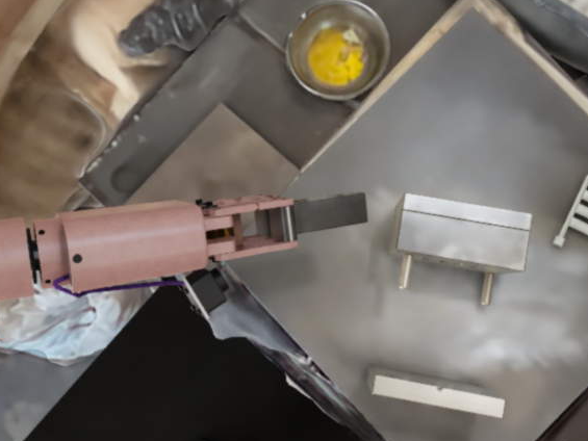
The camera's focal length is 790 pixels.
From the lens, the silver mould block at (435, 226) is about 59.9 cm away.
The spot at pixel (200, 184) lies at roughly 79.4 cm from the camera.
The distance from the camera to the spot at pixel (126, 77) minus the distance to the spot at pixel (369, 357) comes out to 16.9 cm.
A straight line from the silver mould block at (435, 226) to the spot at pixel (369, 357) would be 14.7 cm long.
The spot at pixel (318, 317) has a depth from the camera of 68.9 cm.
The distance of the spot at pixel (318, 317) from the spot at pixel (200, 184) is about 19.7 cm.
